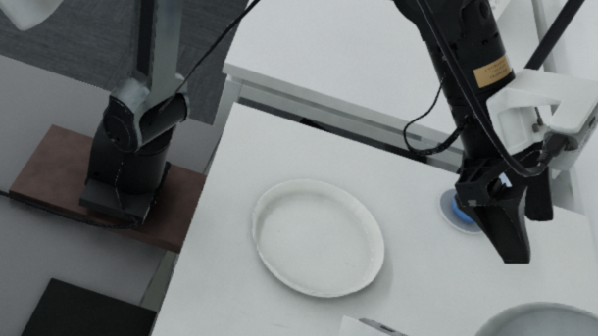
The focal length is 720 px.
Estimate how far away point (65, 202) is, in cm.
93.9
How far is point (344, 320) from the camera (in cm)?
62.6
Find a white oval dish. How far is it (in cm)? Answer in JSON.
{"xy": [307, 241], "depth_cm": 96.6}
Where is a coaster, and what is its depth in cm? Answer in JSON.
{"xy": [444, 201], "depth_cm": 109.2}
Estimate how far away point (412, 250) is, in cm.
101.0
